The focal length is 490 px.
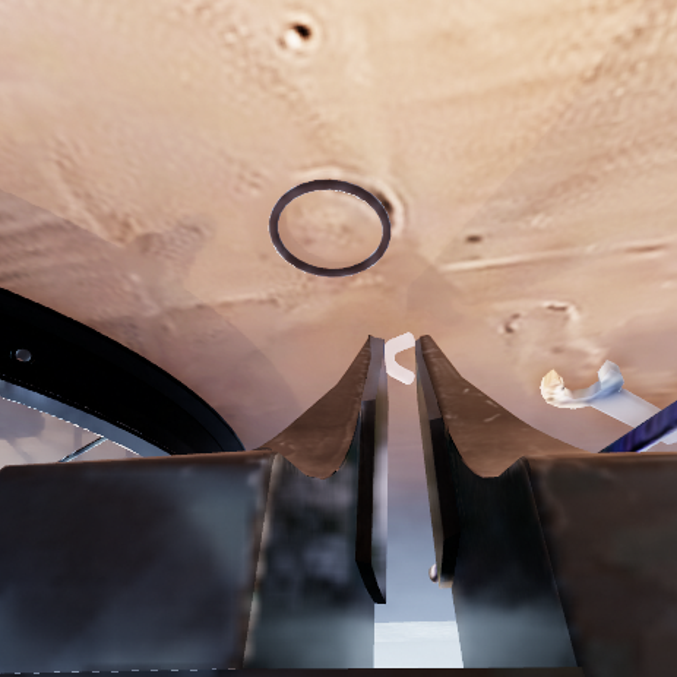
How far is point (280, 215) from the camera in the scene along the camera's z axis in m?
0.121

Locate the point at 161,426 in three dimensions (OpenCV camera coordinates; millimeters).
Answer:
(-64, 32, 185)

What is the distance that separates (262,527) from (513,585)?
2.2 centimetres

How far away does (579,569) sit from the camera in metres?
0.027

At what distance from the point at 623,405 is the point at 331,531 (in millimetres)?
167

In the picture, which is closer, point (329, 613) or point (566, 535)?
point (566, 535)

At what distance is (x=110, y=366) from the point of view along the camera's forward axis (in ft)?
0.565

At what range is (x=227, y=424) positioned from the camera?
21.0 cm

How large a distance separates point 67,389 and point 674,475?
0.546 ft

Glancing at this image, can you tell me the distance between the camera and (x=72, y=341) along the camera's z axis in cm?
16.4

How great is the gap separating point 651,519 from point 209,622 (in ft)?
0.083

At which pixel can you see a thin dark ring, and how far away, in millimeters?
[306, 187], 114 millimeters

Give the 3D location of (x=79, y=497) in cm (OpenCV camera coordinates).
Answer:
(-1.6, 1.0, 3.3)

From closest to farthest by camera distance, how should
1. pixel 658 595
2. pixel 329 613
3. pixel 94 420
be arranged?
pixel 658 595 < pixel 329 613 < pixel 94 420

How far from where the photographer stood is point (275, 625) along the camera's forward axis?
0.033 m

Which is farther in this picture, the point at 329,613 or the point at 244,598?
the point at 329,613

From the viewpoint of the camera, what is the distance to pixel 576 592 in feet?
0.086

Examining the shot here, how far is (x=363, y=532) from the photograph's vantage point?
0.081 m
